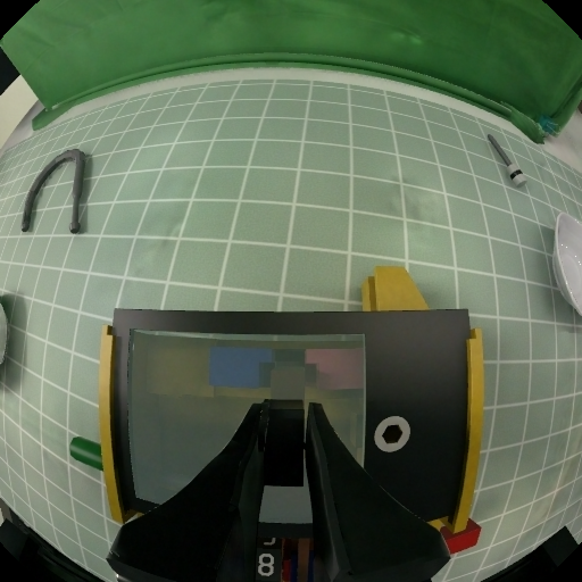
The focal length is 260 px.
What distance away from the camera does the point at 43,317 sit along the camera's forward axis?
0.19m

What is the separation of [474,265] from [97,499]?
0.41m

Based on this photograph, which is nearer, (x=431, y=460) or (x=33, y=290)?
(x=431, y=460)

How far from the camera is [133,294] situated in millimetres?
198

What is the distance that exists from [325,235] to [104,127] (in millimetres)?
365

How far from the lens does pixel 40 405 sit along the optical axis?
169mm

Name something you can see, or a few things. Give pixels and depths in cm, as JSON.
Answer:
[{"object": "stop pin", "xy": [514, 167], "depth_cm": 21.1}, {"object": "shackle", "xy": [81, 169], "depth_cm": 23.1}, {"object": "case", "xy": [458, 517], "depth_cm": 7.9}]

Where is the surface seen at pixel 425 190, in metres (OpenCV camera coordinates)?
(0.128, -0.096, 0.218)

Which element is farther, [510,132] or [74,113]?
[74,113]

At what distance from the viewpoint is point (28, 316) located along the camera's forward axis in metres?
0.20

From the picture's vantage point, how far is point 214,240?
208 mm

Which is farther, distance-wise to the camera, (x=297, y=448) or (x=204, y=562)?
(x=297, y=448)

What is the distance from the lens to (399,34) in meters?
0.21

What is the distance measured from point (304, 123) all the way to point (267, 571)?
367 millimetres

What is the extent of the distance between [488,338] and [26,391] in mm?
465

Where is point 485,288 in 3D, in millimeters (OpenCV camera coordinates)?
(173, -3, 191)

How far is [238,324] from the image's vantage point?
11.3 centimetres

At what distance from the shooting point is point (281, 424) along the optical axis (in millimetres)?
82
